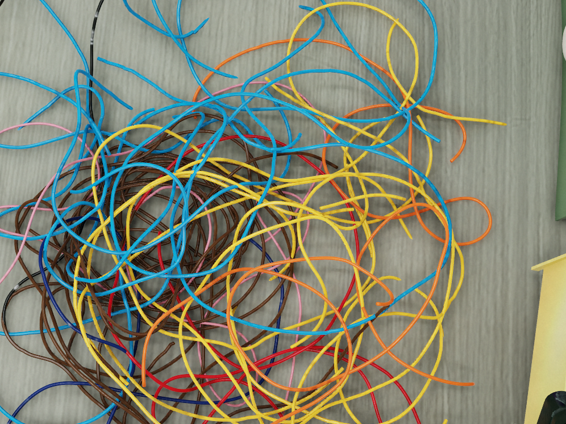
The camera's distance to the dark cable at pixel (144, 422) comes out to 547 mm.
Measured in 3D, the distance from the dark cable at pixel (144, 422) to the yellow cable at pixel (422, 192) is 191 mm.
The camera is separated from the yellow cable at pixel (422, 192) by 592 mm.
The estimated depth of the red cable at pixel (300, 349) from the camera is 580 mm.
